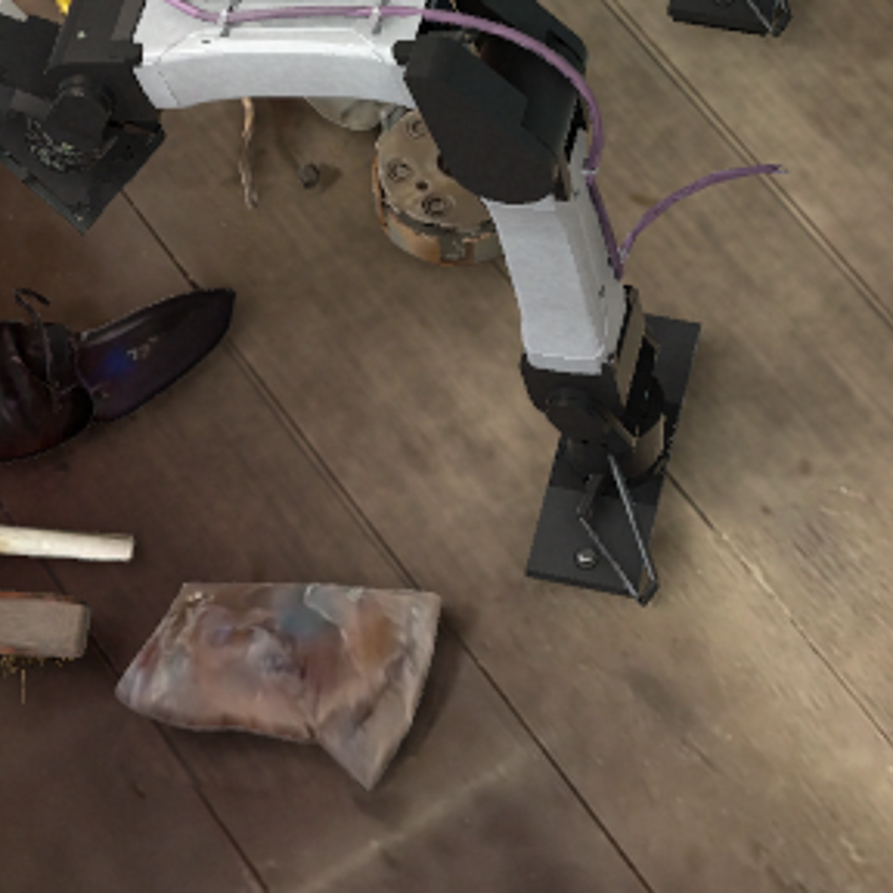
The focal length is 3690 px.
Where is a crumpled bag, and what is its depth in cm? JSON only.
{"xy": [243, 677], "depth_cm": 234.7}
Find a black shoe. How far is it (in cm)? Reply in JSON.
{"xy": [94, 373], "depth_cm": 251.3}
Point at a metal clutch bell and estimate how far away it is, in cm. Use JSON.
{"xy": [398, 231], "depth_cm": 254.1}
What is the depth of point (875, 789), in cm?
232.8
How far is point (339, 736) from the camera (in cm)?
235.0
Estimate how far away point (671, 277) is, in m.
2.530
